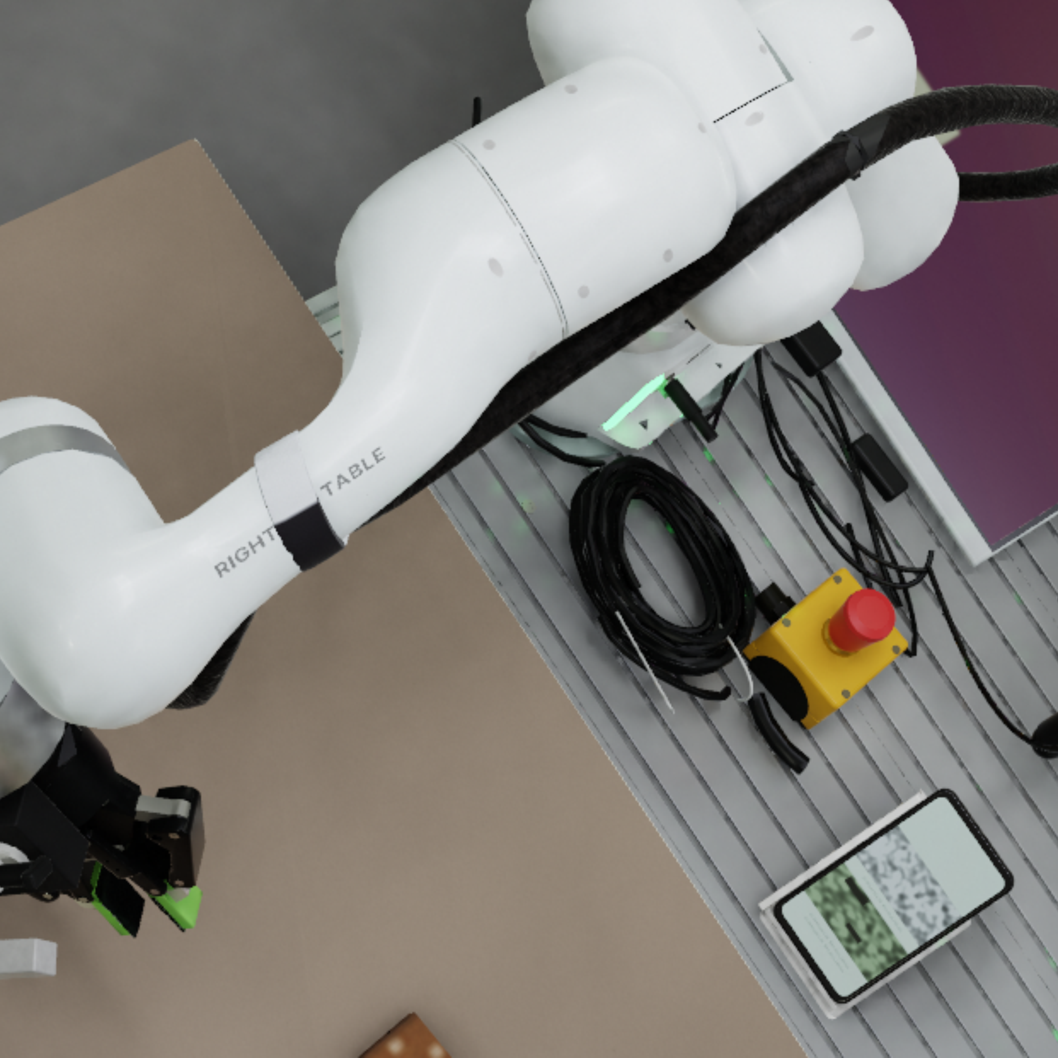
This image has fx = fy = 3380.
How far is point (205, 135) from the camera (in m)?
3.19
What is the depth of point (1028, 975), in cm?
230.5
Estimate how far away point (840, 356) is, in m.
2.41
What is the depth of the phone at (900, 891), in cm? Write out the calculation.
Physical span ≈ 14.6 cm
Opposite edges: (803, 959), (984, 833)
Span in the image = √((984 - 803)² + (959 - 833)²) = 221 px
Depth = focal length · physical span / span in the image = 3380 · 14.6 / 221 = 223.3 cm
